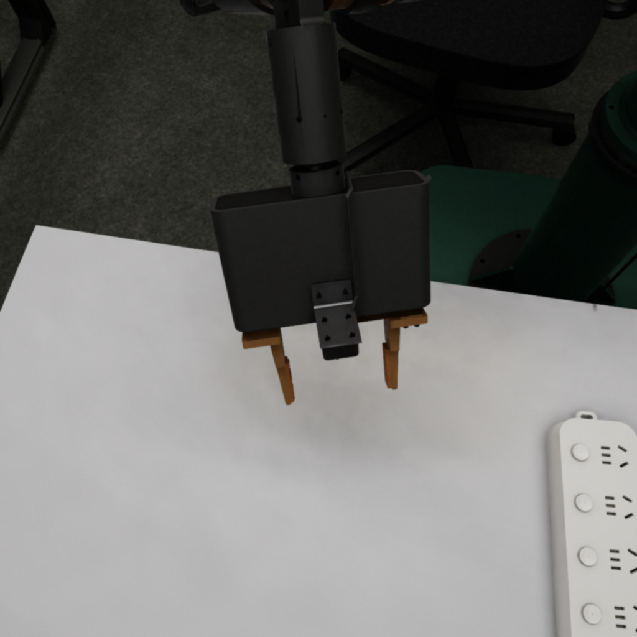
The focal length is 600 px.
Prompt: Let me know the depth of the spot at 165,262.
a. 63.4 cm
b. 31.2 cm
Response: a.

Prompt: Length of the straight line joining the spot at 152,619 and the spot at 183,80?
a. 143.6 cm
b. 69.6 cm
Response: a.

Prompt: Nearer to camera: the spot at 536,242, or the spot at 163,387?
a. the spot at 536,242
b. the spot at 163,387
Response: b.

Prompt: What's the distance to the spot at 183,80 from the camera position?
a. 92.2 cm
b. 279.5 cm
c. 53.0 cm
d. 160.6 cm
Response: d.

